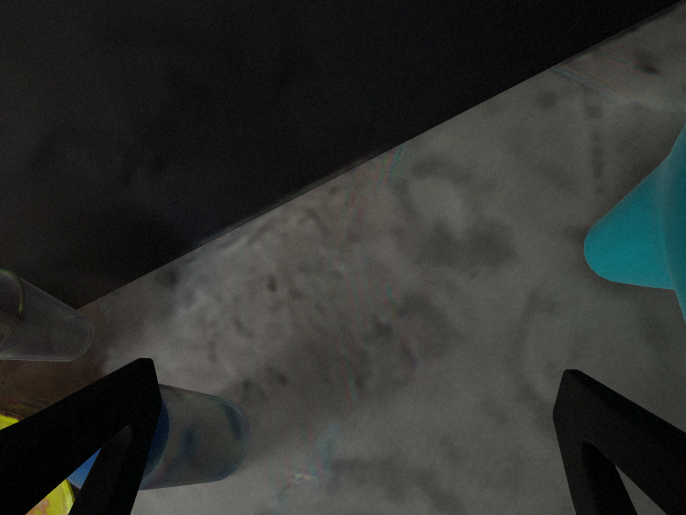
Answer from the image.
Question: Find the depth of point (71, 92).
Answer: 314 mm.

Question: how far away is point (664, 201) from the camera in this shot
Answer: 226 mm.

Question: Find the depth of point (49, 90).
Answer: 308 mm.

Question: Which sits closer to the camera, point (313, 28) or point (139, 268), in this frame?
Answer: Point (313, 28).

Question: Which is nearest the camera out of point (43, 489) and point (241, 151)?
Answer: Point (43, 489).

